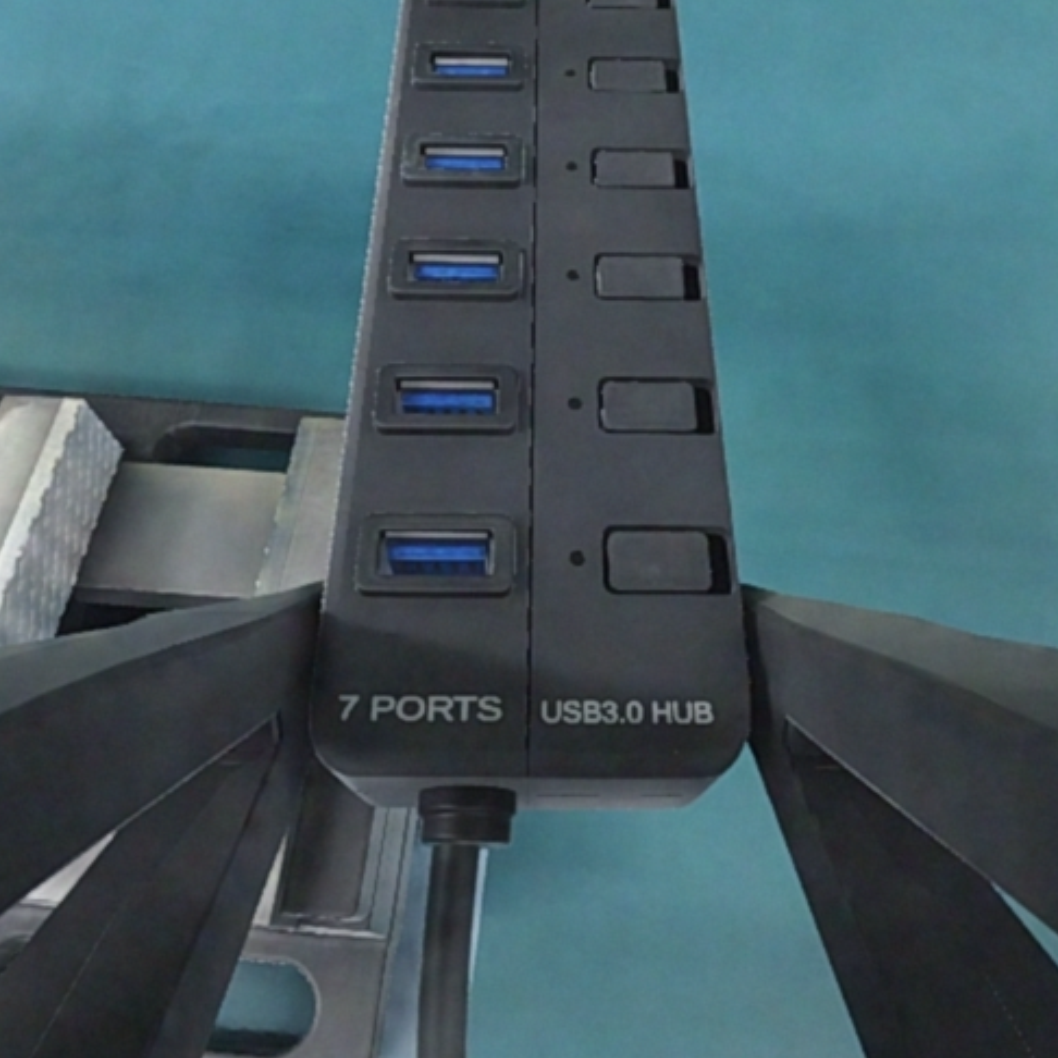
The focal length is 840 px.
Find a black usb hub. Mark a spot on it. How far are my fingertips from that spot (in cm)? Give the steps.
Where the fingertips would meet: at (532, 611), depth: about 10.9 cm
Black usb hub: at (471, 593), depth: about 9.0 cm
Forward = object depth - fingertip depth = 9.0 - 10.9 = -1.9 cm
Right of the fingertips: about -0.6 cm
Down from the fingertips: about -0.4 cm
Total distance = sqrt(forward^2 + right^2 + down^2) = sqrt((-1.9)^2 + (-0.6)^2 + (-0.4)^2) = 2.0 cm
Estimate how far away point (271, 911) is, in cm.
14.0
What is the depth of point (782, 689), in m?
0.085
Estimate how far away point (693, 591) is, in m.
0.093
